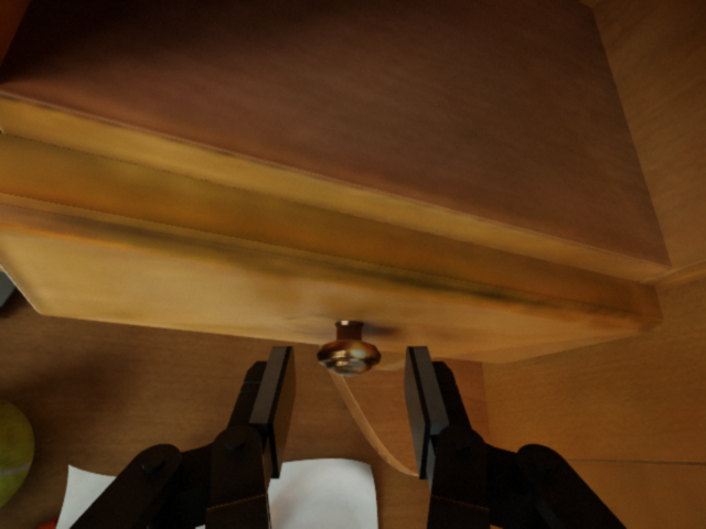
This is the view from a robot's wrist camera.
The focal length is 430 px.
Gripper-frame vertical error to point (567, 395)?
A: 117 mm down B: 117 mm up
A: 117 mm down
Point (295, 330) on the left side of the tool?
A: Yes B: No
A: Yes
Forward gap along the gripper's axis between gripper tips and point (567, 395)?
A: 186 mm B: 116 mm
B: 116 mm
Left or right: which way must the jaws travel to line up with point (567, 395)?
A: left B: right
B: right
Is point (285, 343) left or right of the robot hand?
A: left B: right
A: left
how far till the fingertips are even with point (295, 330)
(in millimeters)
17 mm
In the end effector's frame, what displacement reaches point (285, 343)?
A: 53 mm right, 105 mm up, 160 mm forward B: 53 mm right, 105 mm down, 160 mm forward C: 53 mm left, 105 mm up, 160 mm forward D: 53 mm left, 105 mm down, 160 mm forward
D: 53 mm left, 105 mm down, 160 mm forward
